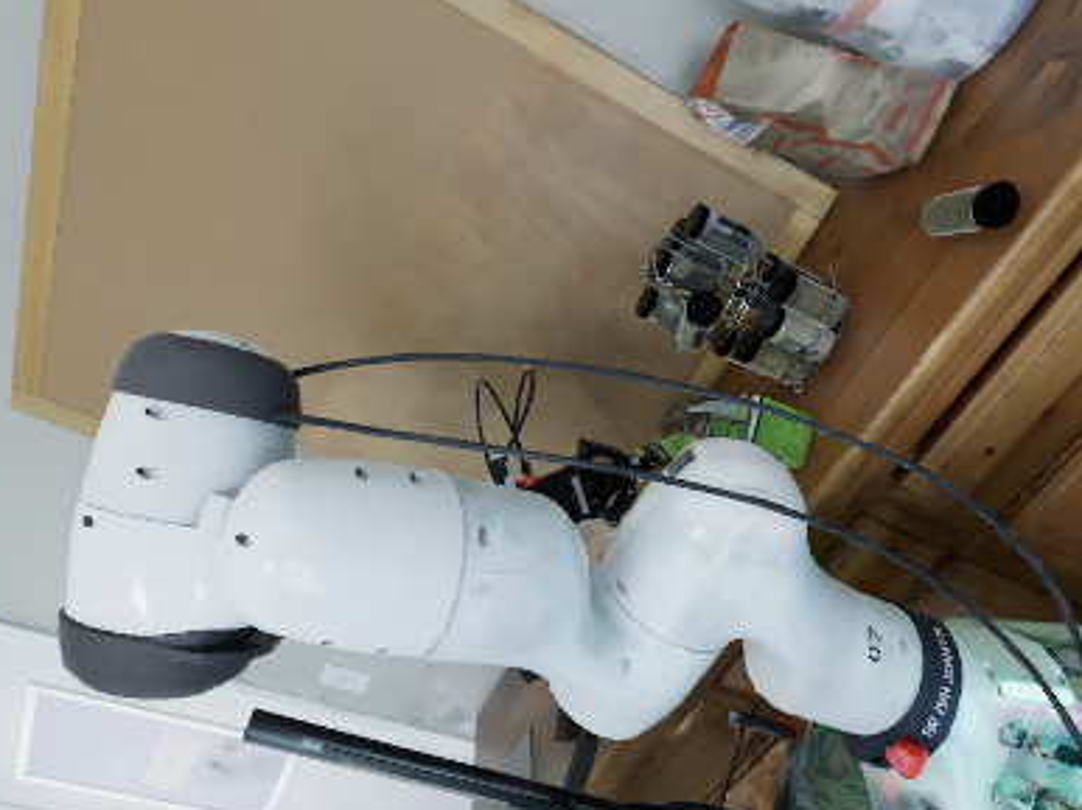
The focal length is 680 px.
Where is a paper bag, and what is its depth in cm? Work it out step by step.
Location: (791, 113)
Endpoints: (704, 70), (930, 138)
Apparent span = sqrt((930 - 704)**2 + (138 - 70)**2) = 236 px
Physical span ~ 31.0 cm
Depth = focal length * physical span / apparent span = 680 * 31.0 / 236 = 89.3 cm
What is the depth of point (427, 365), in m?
1.150
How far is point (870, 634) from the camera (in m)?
0.499
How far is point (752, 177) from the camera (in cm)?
100.3
